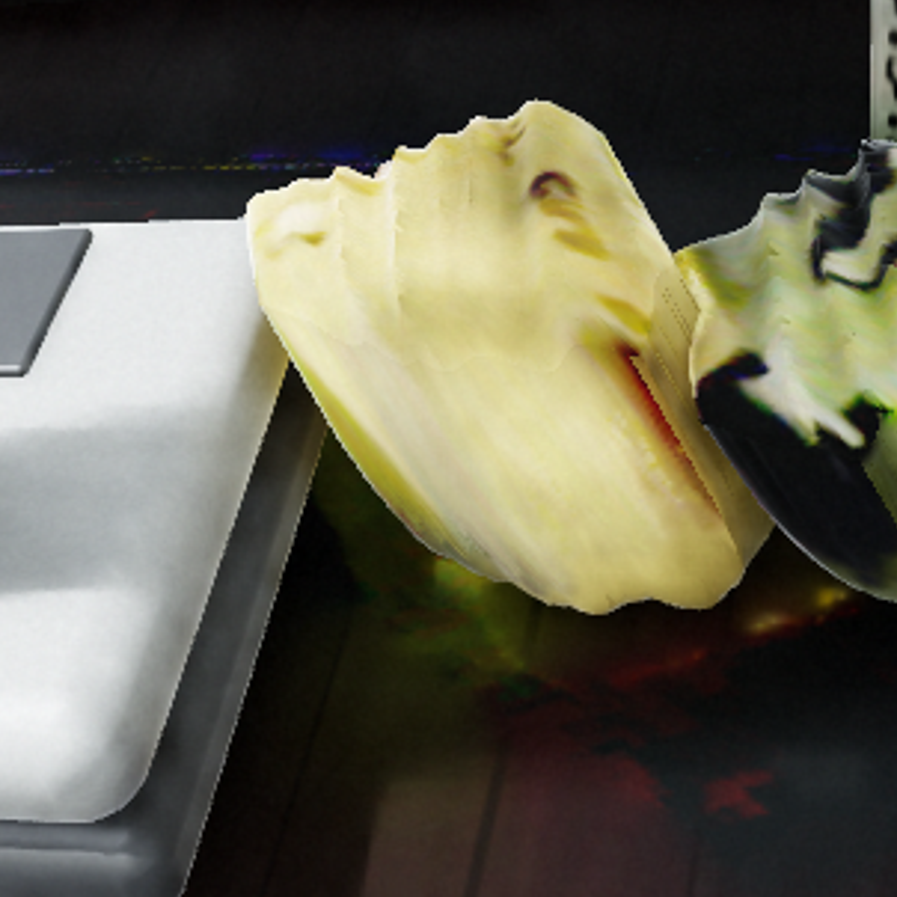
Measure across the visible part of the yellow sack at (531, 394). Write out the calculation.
Real size ≈ 31.5 cm
Edge pixels: (395, 156), (648, 599)
Apparent size = √((648 − 395)² + (599 − 156)²) = 510 px
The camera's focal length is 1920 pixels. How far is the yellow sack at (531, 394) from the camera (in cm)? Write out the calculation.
Distance from the camera = focal length × real size / apparent size = 1920 × 31.5 / 510 = 118.6 cm
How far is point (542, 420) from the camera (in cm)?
110.3
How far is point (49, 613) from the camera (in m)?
1.031
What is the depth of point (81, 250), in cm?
126.6
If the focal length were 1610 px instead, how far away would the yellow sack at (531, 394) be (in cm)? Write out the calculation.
Distance from the camera = focal length × real size / apparent size = 1610 × 31.5 / 510 = 99.4 cm
